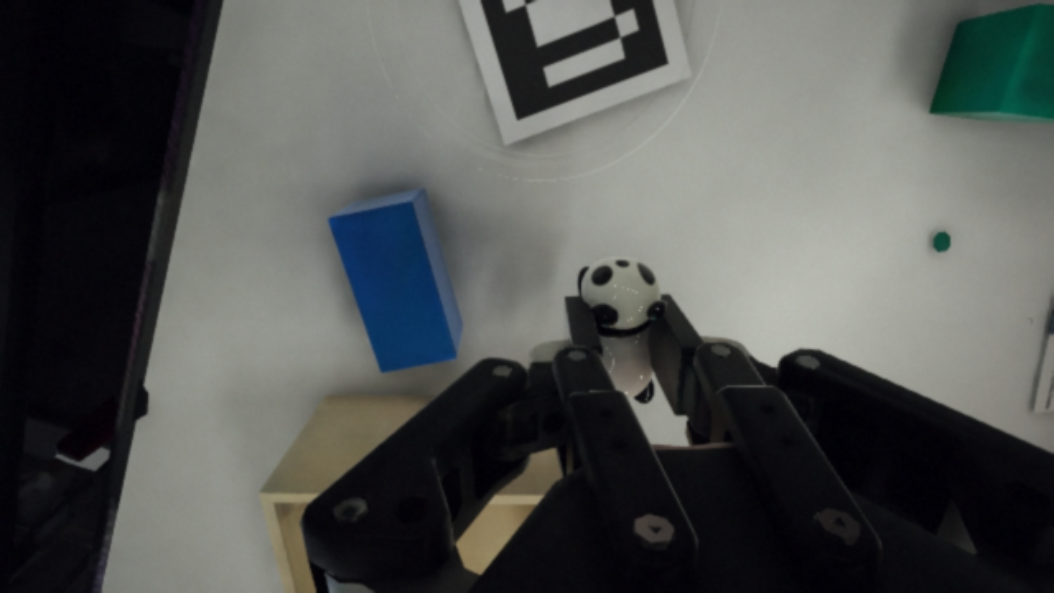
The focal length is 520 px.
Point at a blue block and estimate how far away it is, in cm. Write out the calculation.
Location: (401, 292)
Edge pixels: (375, 197), (421, 365)
Apparent size = √((421 − 375)² + (365 − 197)²) = 174 px
Real size ≈ 6.3 cm
Distance from the camera = focal length × real size / apparent size = 520 × 6.3 / 174 = 18.8 cm
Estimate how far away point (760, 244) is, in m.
0.21
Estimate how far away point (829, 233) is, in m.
0.21
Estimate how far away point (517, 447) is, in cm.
12.3
